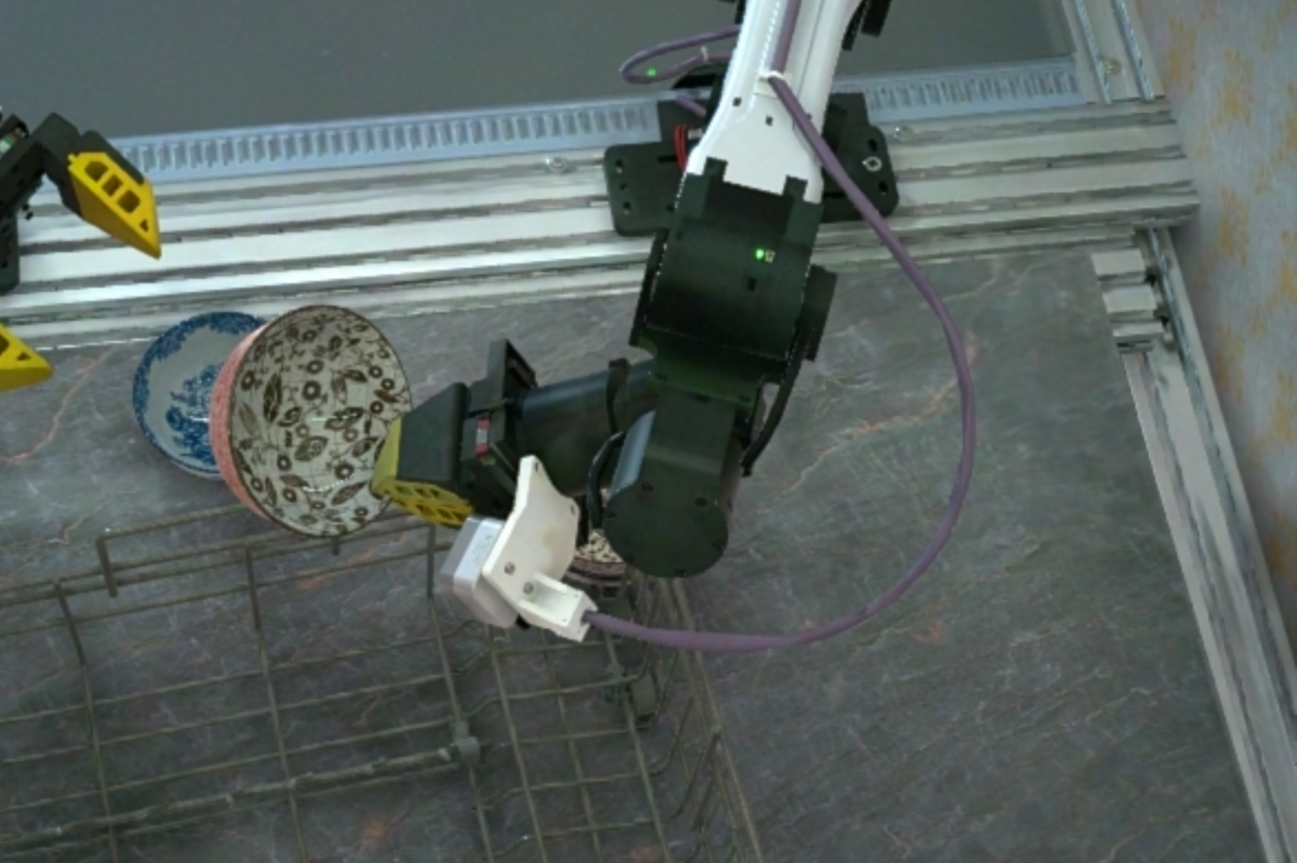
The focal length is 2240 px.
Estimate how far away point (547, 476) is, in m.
1.089
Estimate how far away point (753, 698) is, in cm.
140.0
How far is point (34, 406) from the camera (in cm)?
147.1
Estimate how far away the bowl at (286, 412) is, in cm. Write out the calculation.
Real size ≈ 11.4 cm
Edge pixels: (284, 528), (333, 305)
Apparent size = √((333 − 284)² + (528 − 305)²) = 228 px
Distance from the camera = focal length × real size ÷ apparent size = 2240 × 11.4 ÷ 228 = 112.0 cm
